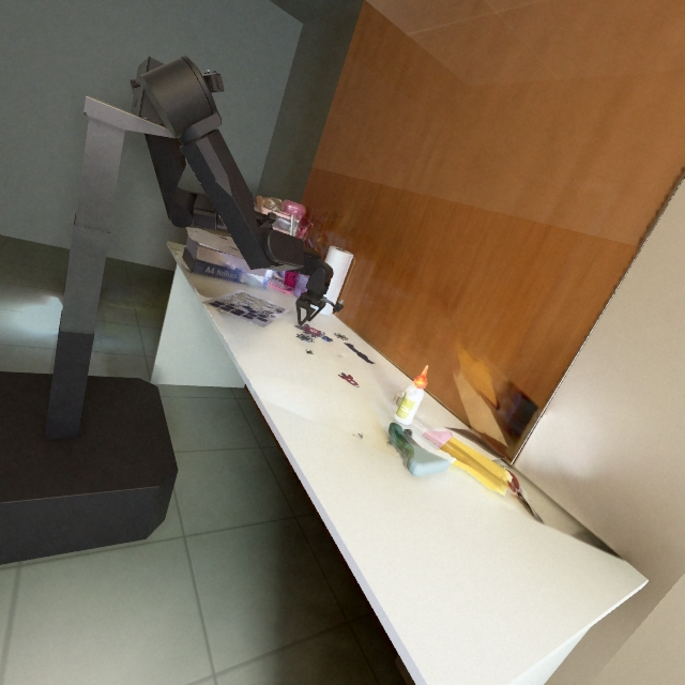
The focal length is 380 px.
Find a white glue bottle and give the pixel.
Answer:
(411, 396)

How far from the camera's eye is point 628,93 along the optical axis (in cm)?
81.9

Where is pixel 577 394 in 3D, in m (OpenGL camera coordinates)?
(0.504, -0.111, -0.825)

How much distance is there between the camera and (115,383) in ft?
4.824

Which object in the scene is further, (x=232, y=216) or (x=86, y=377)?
(x=86, y=377)

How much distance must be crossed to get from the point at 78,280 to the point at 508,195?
44.89 inches

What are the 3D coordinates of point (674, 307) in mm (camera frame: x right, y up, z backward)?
(612, 64, -708)

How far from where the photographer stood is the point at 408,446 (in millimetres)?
776

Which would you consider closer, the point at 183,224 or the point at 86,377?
the point at 86,377

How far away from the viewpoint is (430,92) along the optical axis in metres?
1.303

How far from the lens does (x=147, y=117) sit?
33.59 inches

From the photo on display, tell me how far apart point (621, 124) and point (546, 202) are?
0.197 metres

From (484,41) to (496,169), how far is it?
42.7cm

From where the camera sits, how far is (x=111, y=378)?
1494mm

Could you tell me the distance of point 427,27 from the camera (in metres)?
1.352

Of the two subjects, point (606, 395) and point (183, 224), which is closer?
point (606, 395)

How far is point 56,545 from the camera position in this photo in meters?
1.030

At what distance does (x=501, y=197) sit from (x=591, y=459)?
26.94 inches
